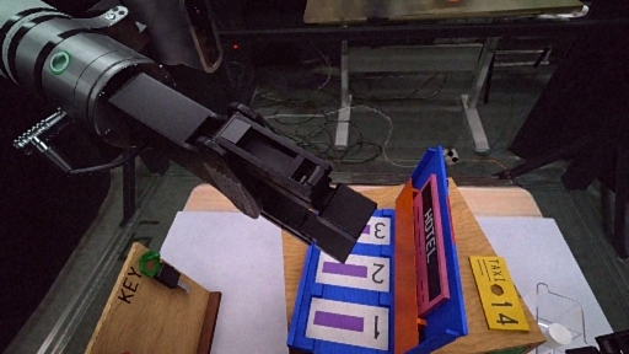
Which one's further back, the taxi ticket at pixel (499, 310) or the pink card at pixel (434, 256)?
the taxi ticket

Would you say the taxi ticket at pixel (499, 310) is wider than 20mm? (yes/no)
yes

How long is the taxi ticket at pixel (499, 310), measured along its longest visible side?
about 74mm

